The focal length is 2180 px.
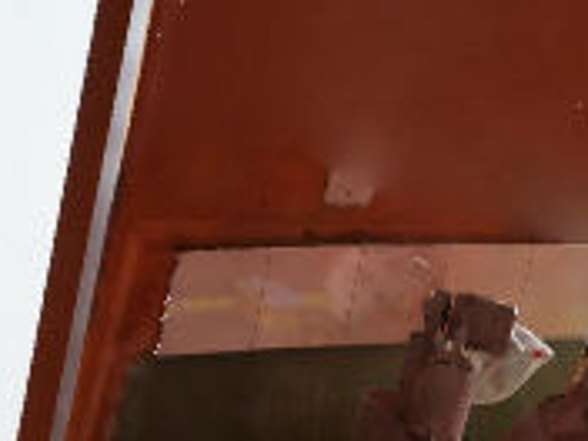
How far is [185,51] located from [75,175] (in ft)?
2.770

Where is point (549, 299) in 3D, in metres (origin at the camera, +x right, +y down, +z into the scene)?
(0.381, 0.117, 3.242)

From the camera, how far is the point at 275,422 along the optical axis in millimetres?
3053

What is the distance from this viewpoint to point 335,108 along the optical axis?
2925 mm

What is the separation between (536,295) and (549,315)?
0.160 feet

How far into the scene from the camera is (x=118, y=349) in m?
2.899

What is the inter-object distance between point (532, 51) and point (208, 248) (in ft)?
1.811

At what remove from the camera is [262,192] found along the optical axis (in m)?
2.920

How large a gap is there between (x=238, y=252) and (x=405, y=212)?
27.9 centimetres

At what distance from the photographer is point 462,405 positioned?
8.184 ft

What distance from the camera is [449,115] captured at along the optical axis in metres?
3.025

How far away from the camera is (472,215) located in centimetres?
312.0

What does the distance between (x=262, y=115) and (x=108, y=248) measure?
268mm

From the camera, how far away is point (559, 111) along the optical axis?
3.128 metres

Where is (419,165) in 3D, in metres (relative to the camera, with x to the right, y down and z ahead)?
(0.174, -0.076, 3.034)

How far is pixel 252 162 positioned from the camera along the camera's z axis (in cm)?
289.4

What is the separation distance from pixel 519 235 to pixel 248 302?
1.509 feet

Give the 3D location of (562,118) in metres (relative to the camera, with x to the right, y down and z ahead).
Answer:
(0.386, -0.146, 3.137)
